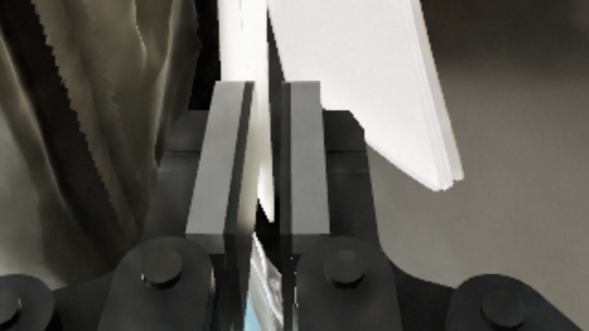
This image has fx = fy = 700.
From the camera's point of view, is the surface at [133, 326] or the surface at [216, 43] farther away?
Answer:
Of the surface at [216, 43] and the surface at [133, 326], the one farther from the camera is the surface at [216, 43].
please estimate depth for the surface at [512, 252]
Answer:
The surface at [512, 252] has a depth from the camera of 21.4 centimeters.
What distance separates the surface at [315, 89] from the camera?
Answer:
From where the picture was taken, the surface at [315, 89] is about 11.6 centimeters away.
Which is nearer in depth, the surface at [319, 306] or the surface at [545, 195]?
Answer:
Measured from the camera, the closer of the surface at [319, 306] and the surface at [545, 195] is the surface at [319, 306].
